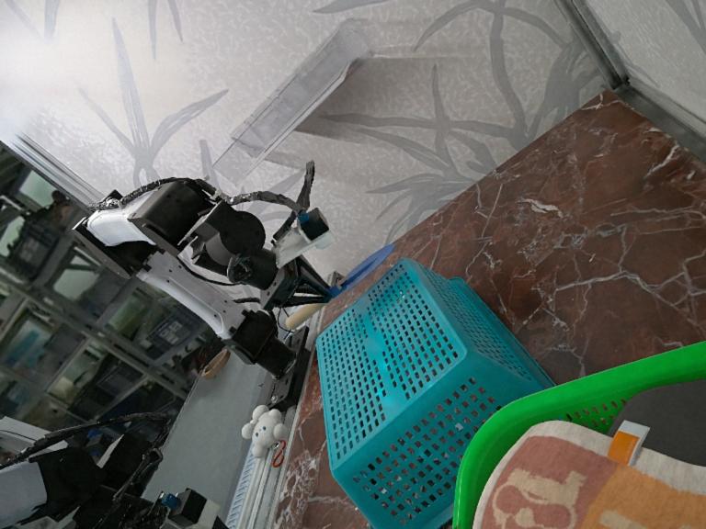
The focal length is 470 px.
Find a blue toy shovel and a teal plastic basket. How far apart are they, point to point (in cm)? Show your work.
Blue toy shovel: pixel (303, 315), depth ≈ 72.3 cm
Teal plastic basket: pixel (504, 386), depth ≈ 45.6 cm
Gap across the image ≈ 22.5 cm
Depth gap = 72.3 - 45.6 = 26.7 cm
Straight-line distance = √(gap across the image² + depth gap²) = √(22.5² + 26.7²) = 34.9 cm
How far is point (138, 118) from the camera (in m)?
1.024
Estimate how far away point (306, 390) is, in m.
0.881
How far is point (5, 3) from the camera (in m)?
0.915
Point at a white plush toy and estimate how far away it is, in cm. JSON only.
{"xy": [267, 434], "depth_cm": 81.2}
